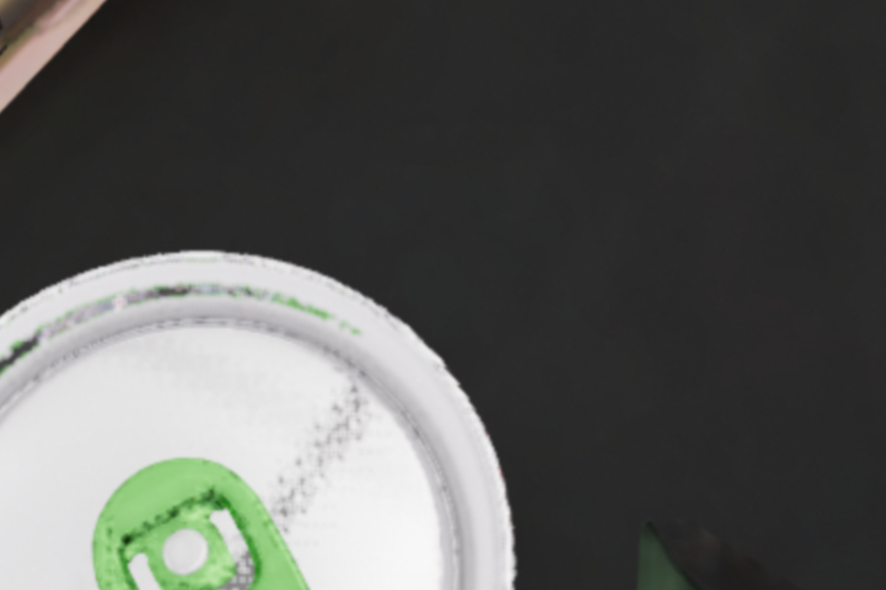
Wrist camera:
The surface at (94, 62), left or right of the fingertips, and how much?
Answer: left 5.1 centimetres
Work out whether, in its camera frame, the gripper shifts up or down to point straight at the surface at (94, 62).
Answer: up
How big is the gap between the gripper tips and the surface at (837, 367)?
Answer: approx. 17.4 centimetres
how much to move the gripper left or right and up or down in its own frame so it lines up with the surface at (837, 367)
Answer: right 11.6 centimetres; down 3.0 centimetres
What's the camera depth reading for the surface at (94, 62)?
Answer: approx. 27.7 centimetres
